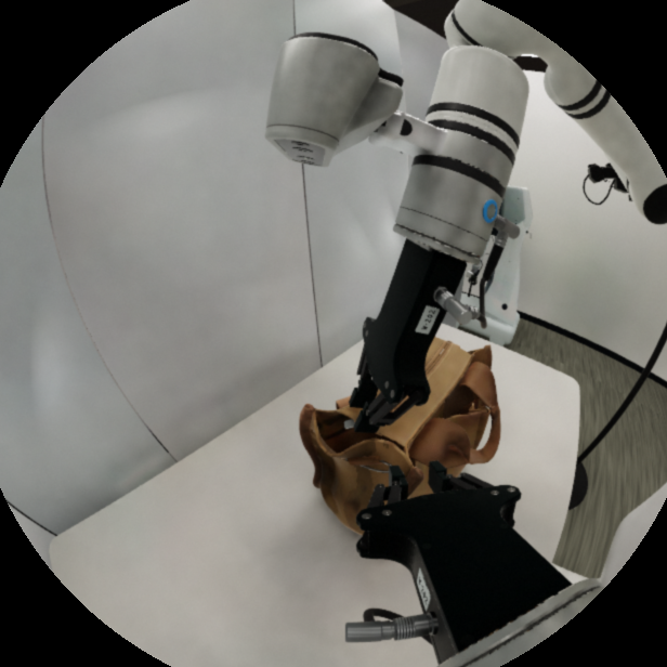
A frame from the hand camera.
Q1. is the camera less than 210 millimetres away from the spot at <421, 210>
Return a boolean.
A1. True

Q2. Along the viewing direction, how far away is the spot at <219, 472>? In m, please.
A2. 0.357 metres.

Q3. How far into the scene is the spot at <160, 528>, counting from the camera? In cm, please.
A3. 25.0 centimetres.

